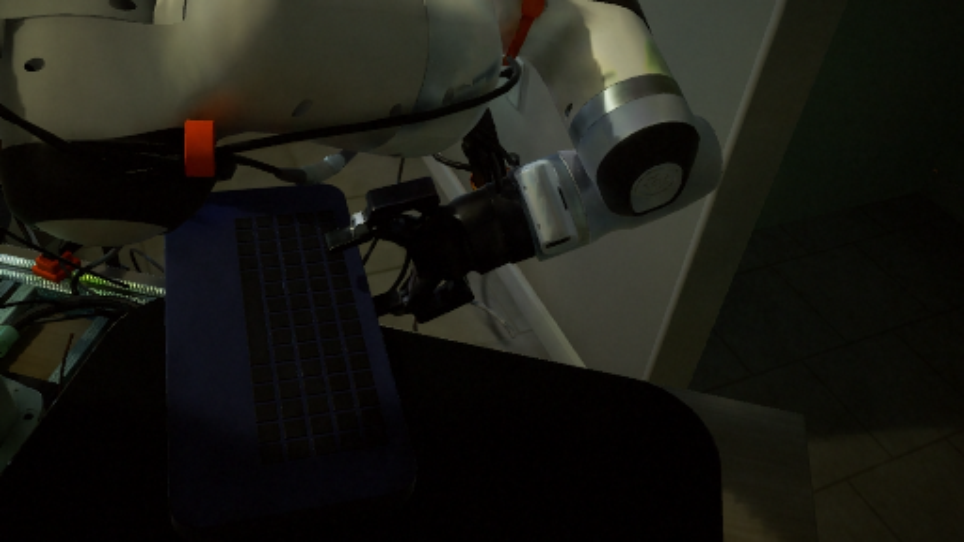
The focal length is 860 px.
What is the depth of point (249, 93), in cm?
43.7
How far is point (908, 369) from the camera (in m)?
2.097
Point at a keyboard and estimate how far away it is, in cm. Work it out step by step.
Location: (307, 435)
Endpoints: (165, 375), (382, 336)
Span in the image = √((382 − 165)² + (375 − 336)²) = 220 px
True span ≈ 17.0 cm
Depth = focal length × true span / span in the image = 860 × 17.0 / 220 = 66.5 cm
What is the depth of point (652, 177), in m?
0.663
